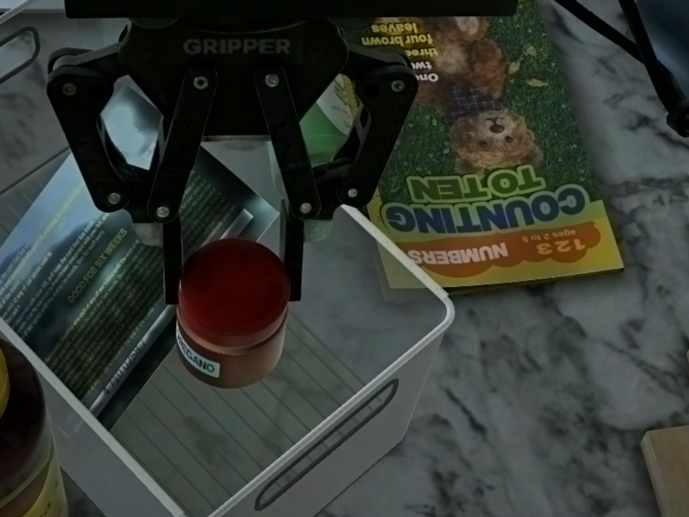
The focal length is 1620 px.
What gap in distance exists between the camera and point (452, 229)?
0.860 metres

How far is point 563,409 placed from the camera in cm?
82.0

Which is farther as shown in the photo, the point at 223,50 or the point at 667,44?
the point at 667,44

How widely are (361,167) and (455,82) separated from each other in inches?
12.03

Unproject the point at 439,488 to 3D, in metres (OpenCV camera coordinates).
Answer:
(0.047, 0.113, 0.793)

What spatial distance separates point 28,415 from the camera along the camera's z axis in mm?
652

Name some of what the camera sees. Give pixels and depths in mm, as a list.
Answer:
- small container (259, 359): 654 mm
- wooden block (680, 468): 791 mm

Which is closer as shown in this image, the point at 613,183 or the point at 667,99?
the point at 667,99

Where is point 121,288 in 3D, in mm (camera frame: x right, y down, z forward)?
(-106, 14, 770)

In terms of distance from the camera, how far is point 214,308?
634 millimetres

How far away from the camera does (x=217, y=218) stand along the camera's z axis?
758 millimetres

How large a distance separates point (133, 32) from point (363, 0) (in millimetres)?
121

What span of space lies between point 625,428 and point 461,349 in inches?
3.64

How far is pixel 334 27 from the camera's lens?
0.595m

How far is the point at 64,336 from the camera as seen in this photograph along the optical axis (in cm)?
77.9

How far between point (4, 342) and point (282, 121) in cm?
15.9

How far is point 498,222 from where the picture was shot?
86.7 centimetres

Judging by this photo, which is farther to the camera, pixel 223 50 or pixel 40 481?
pixel 40 481
